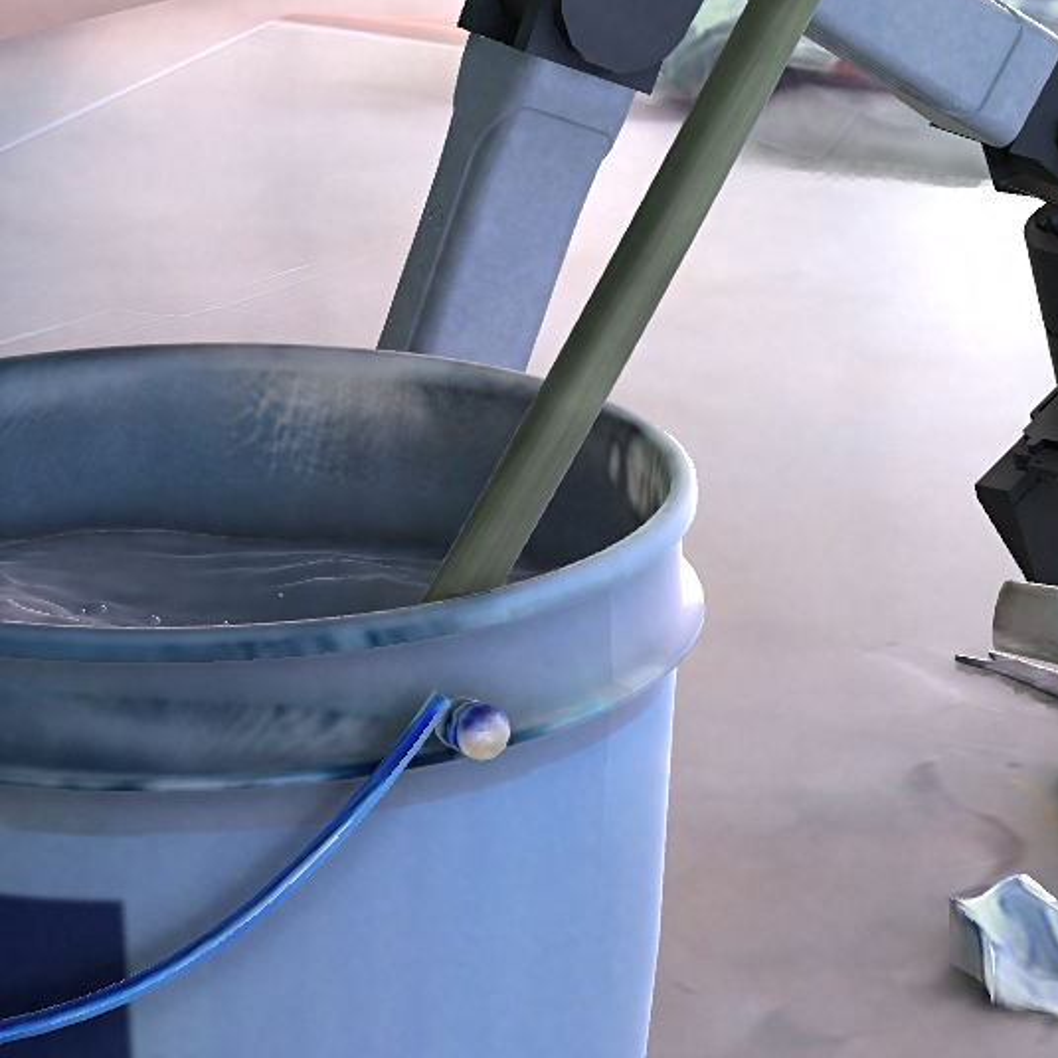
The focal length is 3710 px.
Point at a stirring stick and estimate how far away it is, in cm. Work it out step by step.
Location: (594, 366)
Edge pixels: (617, 249), (672, 279)
Size in the image = √((672 − 617)² + (279 − 249)²) = 63 px
Physical size ≈ 1.6 cm
Depth = focal length × physical size / size in the image = 3710 × 1.6 / 63 = 94.2 cm
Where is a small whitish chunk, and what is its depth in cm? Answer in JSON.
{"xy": [1027, 946], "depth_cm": 147.1}
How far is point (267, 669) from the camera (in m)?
0.95
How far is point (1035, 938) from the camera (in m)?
1.47
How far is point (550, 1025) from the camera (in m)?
1.04
